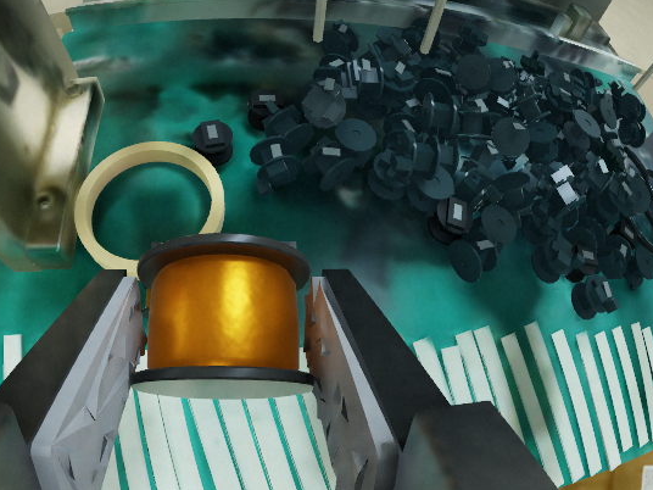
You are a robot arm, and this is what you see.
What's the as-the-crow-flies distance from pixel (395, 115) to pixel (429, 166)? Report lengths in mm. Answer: 57 millimetres.
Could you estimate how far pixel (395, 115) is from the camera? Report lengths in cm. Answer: 31.7 centimetres.
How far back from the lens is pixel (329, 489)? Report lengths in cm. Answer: 22.1 centimetres.
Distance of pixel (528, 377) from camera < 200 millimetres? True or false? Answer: False.
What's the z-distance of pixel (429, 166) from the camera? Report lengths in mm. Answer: 287 millimetres.
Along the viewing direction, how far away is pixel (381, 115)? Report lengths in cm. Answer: 34.3 centimetres.
